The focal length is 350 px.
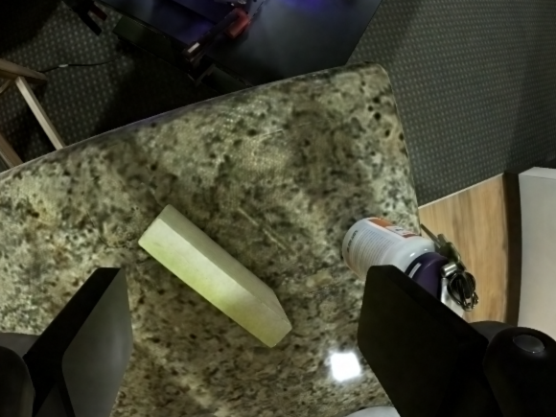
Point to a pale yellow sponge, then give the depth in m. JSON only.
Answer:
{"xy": [180, 235], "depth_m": 0.199}

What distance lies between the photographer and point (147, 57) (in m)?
1.098

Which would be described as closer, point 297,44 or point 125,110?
point 297,44

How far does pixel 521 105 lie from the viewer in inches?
57.63

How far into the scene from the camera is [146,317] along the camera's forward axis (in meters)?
0.270

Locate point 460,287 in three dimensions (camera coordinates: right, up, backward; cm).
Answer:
(10.7, -4.5, -18.2)

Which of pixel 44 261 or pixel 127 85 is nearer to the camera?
pixel 44 261

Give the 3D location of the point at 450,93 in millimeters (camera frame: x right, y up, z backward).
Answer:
(774, 488, -1360)

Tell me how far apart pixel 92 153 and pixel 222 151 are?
103 mm

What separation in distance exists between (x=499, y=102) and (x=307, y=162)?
1.648m

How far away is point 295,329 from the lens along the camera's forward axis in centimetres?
29.9

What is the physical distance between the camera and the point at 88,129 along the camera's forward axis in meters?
1.096

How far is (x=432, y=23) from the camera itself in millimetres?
1296

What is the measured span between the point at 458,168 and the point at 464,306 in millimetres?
1447

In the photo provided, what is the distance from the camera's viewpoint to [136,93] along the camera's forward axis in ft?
3.648

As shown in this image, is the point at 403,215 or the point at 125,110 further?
the point at 125,110

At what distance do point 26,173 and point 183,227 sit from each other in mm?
148

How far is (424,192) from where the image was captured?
4.597ft
